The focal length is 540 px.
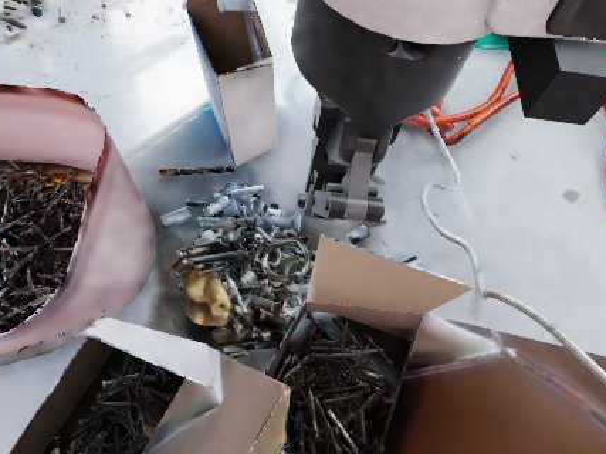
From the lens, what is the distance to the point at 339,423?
24.4 cm

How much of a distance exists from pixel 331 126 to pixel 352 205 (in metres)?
0.041

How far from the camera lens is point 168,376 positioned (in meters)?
0.272

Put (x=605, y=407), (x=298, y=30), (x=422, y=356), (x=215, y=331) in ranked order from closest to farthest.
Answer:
(x=605, y=407), (x=298, y=30), (x=422, y=356), (x=215, y=331)

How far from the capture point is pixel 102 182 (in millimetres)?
293

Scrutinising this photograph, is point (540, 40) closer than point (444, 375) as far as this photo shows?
Yes

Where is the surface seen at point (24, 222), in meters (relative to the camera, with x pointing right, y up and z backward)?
(-0.173, 0.003, -0.340)

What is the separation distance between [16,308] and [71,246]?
48mm

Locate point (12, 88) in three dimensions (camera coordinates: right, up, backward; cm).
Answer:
(-17.0, 8.1, -31.9)

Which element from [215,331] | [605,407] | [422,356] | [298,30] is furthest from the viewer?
[215,331]

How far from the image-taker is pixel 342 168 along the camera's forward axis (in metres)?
0.287

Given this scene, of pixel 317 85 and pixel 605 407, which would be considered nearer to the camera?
pixel 605 407

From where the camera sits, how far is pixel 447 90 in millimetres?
228

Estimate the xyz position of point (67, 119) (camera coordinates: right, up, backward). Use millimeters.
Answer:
(-143, 65, -332)

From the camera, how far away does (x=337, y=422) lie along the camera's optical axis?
0.799 ft

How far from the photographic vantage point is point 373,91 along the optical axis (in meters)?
0.211

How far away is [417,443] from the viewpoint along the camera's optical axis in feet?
0.724

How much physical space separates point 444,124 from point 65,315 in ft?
0.863

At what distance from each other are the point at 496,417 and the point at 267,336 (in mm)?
139

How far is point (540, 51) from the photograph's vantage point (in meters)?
0.202

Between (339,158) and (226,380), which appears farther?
(339,158)

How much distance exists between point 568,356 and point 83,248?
0.735 ft

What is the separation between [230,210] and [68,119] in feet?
0.366
